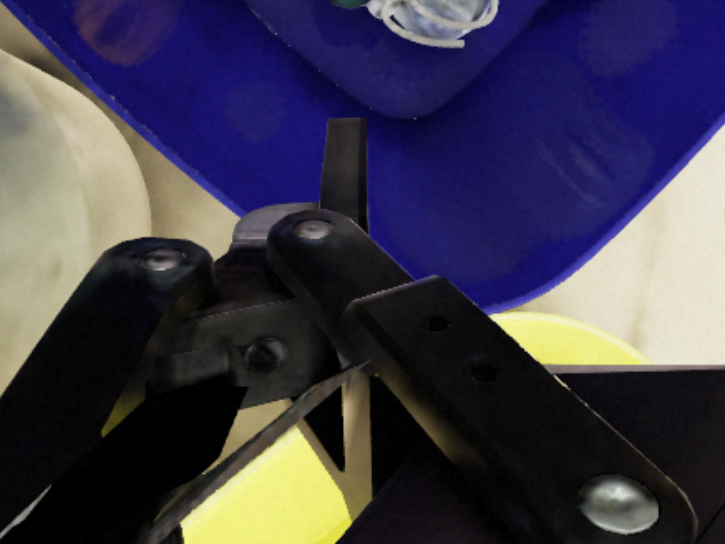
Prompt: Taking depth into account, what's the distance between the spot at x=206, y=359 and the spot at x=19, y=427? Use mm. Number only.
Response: 33

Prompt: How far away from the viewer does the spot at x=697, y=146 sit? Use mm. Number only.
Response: 214

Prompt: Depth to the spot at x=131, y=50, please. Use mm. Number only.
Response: 235

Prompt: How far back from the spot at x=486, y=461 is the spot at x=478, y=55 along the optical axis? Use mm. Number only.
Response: 212

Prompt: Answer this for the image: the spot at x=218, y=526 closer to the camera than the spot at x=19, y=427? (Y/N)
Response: N

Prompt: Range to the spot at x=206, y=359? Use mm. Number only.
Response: 116

